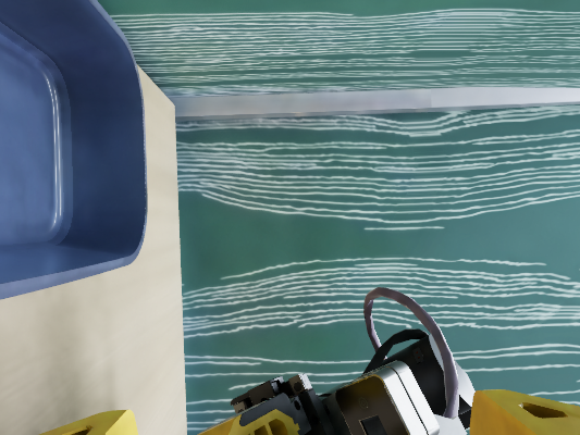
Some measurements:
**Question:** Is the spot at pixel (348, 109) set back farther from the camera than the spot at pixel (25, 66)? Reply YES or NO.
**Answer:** YES

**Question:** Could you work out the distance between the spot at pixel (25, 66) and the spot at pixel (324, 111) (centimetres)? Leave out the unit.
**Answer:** 55.3

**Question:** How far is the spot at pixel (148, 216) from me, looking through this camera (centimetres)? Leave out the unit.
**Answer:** 57.9

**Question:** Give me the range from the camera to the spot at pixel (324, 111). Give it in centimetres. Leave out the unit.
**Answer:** 78.9

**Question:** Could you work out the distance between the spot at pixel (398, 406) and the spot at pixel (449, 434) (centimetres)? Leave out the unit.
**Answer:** 4.8

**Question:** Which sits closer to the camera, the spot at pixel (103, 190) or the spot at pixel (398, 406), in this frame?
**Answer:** spot at pixel (398, 406)

